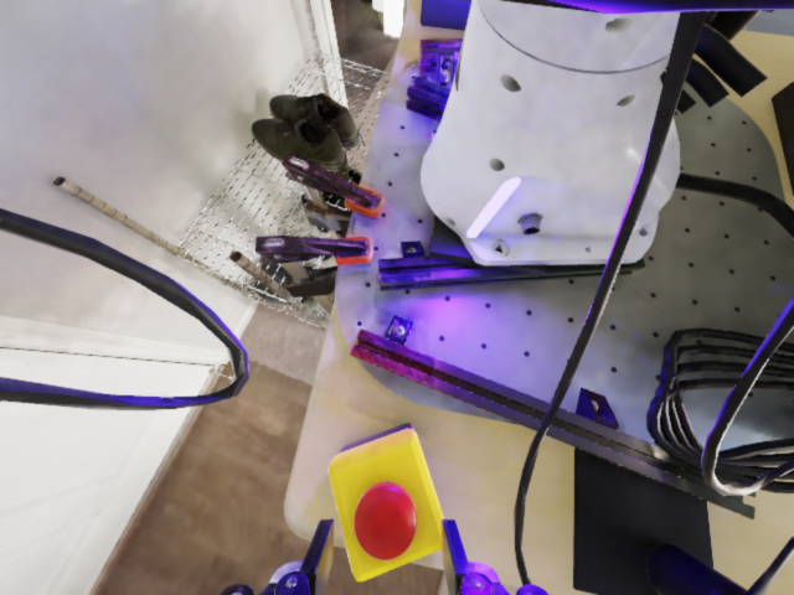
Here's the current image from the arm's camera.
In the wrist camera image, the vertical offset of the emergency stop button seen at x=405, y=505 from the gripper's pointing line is 0.010 m up.
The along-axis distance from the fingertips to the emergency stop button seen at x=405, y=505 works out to 0.010 m.
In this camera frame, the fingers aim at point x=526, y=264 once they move up.
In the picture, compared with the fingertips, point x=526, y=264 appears higher.
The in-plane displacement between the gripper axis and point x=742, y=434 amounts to 0.309 m right and 0.025 m up.
